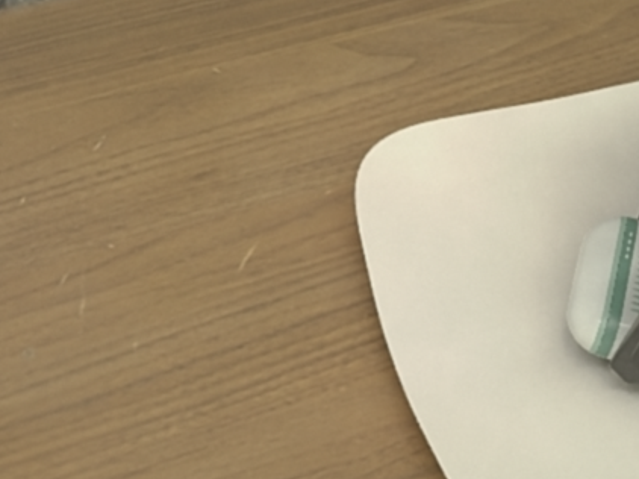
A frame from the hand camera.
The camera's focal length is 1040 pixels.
Question: How far is the spot at pixel 323,388 from where the picture was taken? Answer in a sentence.
Answer: I'd say 39.6 cm.

Question: How far away does the spot at pixel 88,150 sit from the point where this was shot? Tell me briefly.
Answer: 45.7 cm.

Question: How distant is the spot at pixel 532,17 from the spot at pixel 323,388? Tell me briefly.
Answer: Somewhere around 23.0 cm.

Question: Tell me how far into the scene the spot at pixel 120,209 sits, measured from the camera. Tell me briefly.
Answer: About 43.9 cm from the camera.

Question: Distance between the spot at pixel 394,191 and the spot at pixel 486,68 please
Tell me briefly.
Answer: Straight line: 10.5 cm.

Question: Give me the range from the camera to the spot at pixel 532,17. Tell me briefly.
Answer: About 51.6 cm.

Question: what is distance of the spot at pixel 394,191 to the camera
Tell me briefly.
Answer: Estimated at 42.5 cm.

